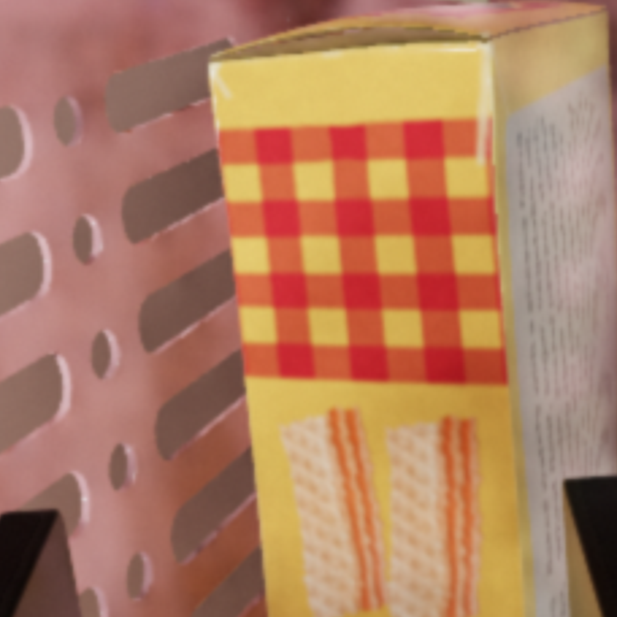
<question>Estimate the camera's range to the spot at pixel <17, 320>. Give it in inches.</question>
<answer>~7.5 inches</answer>
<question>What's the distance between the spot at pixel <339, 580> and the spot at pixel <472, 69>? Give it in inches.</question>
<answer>~2.7 inches</answer>
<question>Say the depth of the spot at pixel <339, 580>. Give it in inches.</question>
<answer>~7.4 inches</answer>
